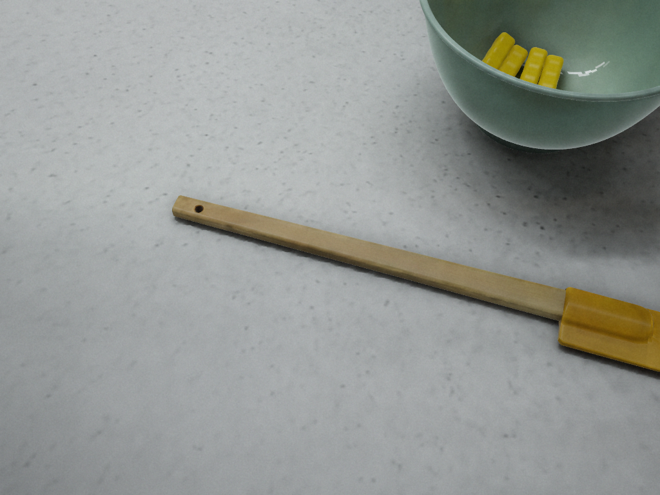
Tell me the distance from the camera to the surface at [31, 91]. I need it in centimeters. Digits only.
47.5
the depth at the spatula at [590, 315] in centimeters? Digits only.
37.9
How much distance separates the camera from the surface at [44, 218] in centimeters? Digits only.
41.6
